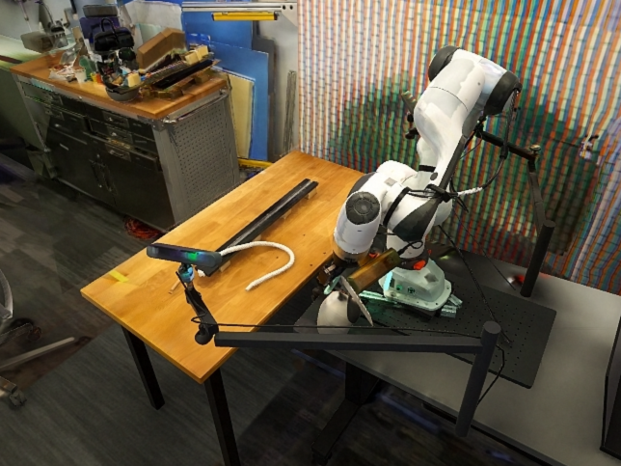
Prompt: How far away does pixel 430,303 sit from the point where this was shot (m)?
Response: 1.45 m

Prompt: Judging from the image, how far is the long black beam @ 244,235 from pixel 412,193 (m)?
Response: 0.90 m

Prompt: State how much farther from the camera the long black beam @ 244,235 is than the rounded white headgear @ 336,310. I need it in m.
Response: 0.48 m

